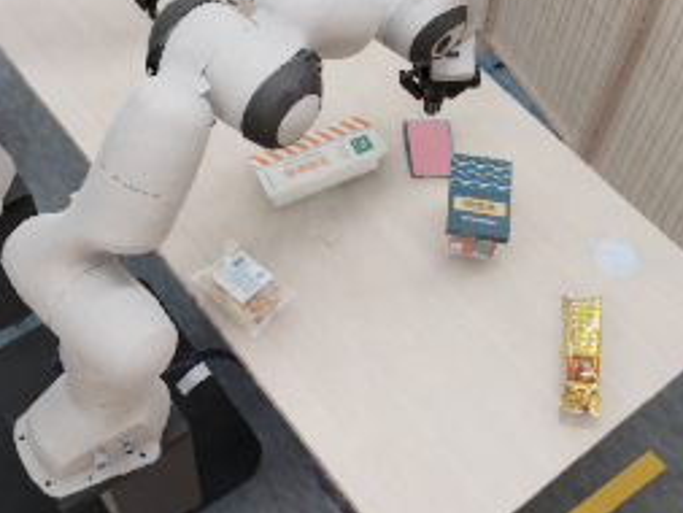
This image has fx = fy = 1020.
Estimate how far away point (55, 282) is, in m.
1.17
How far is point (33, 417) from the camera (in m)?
1.40
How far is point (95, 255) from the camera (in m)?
1.19
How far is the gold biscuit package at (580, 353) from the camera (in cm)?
157.1
